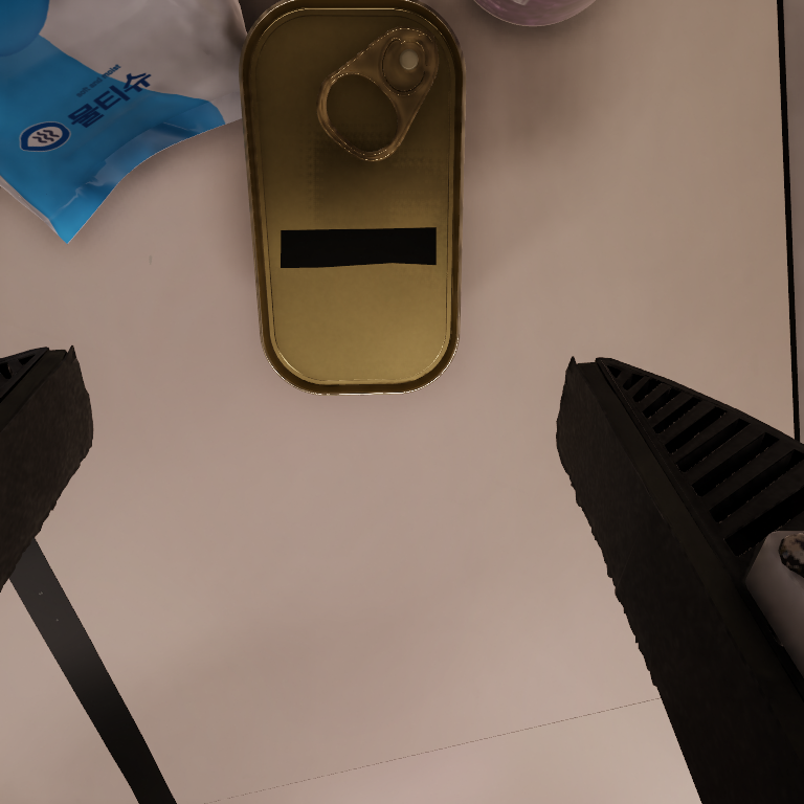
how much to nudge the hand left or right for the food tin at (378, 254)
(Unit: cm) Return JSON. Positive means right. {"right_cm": 1.1}
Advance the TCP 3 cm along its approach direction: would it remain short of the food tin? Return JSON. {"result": true}
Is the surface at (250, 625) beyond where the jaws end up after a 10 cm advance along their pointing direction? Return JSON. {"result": false}
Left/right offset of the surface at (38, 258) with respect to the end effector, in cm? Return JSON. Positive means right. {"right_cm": -10.5}
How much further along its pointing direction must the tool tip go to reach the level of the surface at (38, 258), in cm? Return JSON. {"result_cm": 9.9}
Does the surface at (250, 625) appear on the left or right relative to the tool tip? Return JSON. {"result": "left"}
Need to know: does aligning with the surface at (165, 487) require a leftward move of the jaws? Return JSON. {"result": true}
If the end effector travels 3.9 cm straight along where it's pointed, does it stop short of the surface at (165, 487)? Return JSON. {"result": true}
